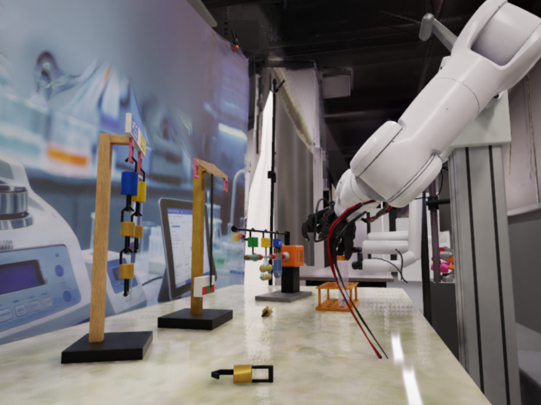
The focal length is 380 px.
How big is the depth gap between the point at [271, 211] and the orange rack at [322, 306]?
approx. 124.7 cm
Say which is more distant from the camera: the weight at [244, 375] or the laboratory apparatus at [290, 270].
the laboratory apparatus
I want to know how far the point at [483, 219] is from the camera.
approx. 77.7 cm
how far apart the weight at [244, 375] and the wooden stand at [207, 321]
approx. 31.8 cm
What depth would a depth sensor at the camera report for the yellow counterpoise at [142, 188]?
approx. 66.2 cm
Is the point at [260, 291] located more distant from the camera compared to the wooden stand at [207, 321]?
yep
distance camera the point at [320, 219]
approx. 141.0 cm
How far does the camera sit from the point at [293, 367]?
approx. 51.0 cm
